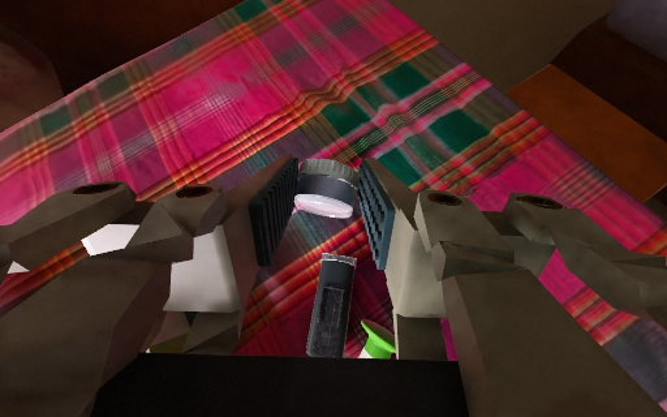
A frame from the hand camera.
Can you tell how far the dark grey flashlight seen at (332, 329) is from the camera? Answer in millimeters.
140 millimeters.

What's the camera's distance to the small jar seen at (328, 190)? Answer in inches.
3.2 inches.

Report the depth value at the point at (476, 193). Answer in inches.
7.0 inches.

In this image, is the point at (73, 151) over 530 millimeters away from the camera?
No.

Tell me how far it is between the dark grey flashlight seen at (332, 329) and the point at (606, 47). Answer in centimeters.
132.4 centimeters.

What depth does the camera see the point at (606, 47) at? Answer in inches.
29.1 inches.

